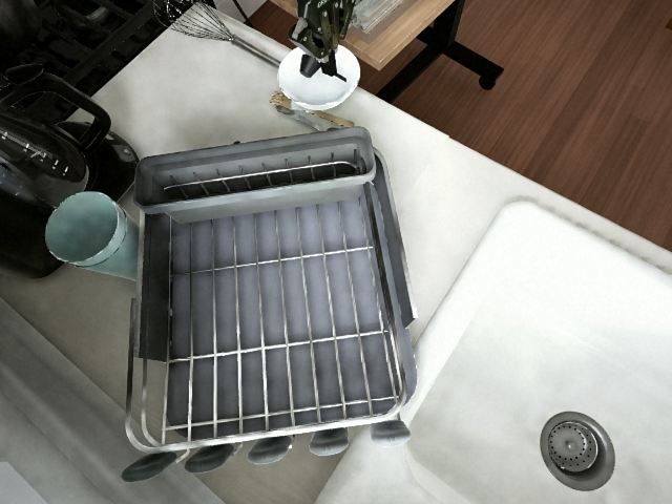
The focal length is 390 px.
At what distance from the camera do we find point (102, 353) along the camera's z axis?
0.54 meters

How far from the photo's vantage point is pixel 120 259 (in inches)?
18.14

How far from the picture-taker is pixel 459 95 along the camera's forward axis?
5.787ft

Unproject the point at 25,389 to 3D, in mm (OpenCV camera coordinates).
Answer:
(-358, 158, 445)

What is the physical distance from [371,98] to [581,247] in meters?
0.40

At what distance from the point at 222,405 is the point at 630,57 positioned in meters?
2.27

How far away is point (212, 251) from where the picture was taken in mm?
526

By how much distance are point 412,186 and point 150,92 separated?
0.49 metres

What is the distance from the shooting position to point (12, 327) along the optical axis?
21.57 inches

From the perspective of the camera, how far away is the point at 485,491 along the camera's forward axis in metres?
0.61

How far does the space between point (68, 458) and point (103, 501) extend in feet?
0.21

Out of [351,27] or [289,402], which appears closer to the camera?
[289,402]

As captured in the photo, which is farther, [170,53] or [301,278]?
[170,53]

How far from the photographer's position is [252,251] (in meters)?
0.54

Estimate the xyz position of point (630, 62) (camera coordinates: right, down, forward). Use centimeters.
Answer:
(135.4, -87.1, 177.5)

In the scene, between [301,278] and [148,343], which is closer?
[148,343]

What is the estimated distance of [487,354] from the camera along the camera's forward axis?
0.69m
